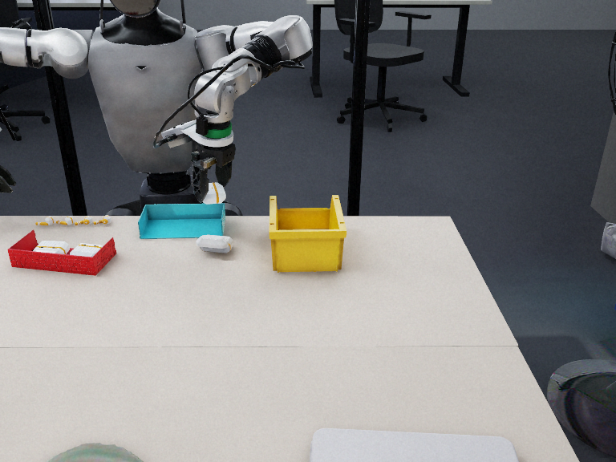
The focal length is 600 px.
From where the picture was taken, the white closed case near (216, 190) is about 101.8 centimetres away.
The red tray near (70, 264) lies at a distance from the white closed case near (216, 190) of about 26.0 centimetres.
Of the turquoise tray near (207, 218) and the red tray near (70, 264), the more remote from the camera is the turquoise tray.
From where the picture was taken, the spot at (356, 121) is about 206.3 centimetres away.
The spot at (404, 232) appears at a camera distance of 109.2 centimetres.
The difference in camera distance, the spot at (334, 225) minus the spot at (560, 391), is -74.1 centimetres.
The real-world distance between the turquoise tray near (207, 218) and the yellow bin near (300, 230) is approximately 27.3 centimetres.
